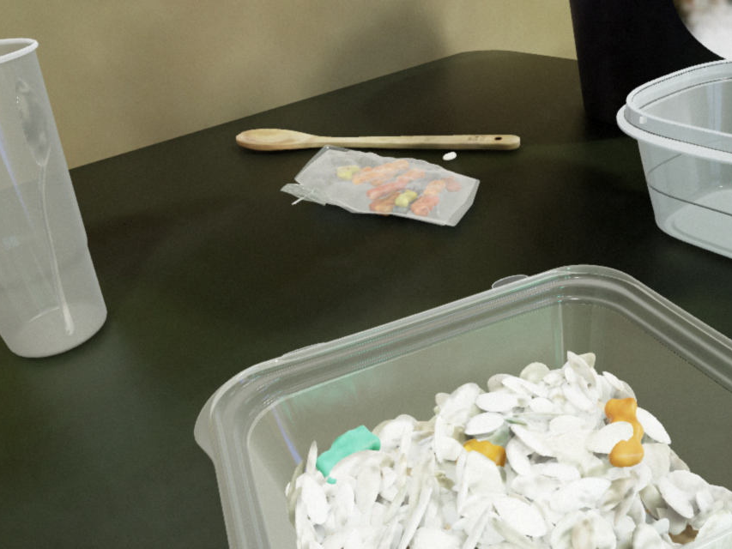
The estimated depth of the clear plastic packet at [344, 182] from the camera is 0.511 meters.
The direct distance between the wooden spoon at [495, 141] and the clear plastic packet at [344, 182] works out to 0.163 meters.
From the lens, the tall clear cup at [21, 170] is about 0.331 meters away.
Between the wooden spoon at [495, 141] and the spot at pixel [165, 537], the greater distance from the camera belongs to the wooden spoon at [495, 141].
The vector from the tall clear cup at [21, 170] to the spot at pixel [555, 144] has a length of 0.441 meters.
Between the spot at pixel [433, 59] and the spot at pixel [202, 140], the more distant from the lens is the spot at pixel [433, 59].
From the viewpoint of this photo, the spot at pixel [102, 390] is 0.354 meters away.
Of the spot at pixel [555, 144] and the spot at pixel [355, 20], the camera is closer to the spot at pixel [555, 144].
